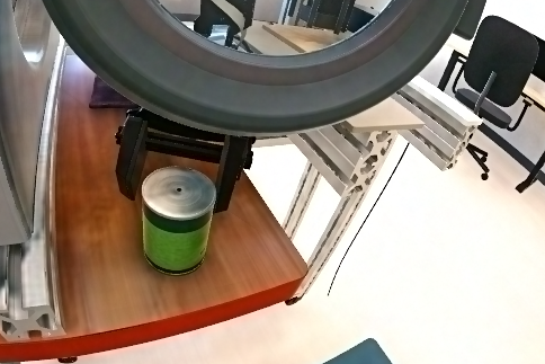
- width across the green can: 4.0 cm
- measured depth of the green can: 18.1 cm
